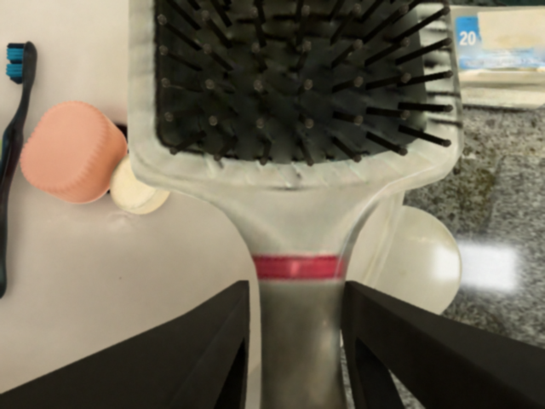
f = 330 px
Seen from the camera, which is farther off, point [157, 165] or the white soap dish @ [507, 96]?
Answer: the white soap dish @ [507, 96]
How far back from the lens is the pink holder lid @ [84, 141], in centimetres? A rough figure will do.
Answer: 21 cm
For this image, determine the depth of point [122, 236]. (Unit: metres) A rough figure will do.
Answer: 0.23 m
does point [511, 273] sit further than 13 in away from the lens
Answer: no
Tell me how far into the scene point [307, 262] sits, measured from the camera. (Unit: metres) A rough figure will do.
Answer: 0.08 m
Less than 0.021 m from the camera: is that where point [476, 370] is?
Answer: no
